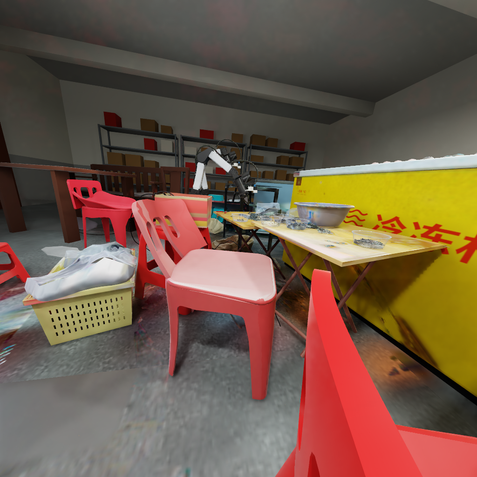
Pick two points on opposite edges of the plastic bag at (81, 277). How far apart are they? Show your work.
Physical size ≈ 14.1 cm
Endpoints: (77, 258), (84, 290)
Apparent size = √((84 - 77)² + (290 - 258)²) = 33 px
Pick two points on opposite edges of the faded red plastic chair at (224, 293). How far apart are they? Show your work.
Physical size ≈ 39.5 cm
Endpoints: (168, 307), (275, 282)
Apparent size = √((275 - 168)² + (307 - 282)²) = 110 px
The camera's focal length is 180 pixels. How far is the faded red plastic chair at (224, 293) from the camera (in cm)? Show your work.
Distance from the camera = focal length · physical size / apparent size = 180 · 39.5 / 110 = 64.6 cm
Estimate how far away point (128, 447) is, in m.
0.486
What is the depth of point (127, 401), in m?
0.585
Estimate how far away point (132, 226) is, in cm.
245.5
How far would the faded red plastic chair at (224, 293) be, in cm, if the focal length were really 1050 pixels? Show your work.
Distance from the camera = focal length · physical size / apparent size = 1050 · 39.5 / 110 = 377.0 cm
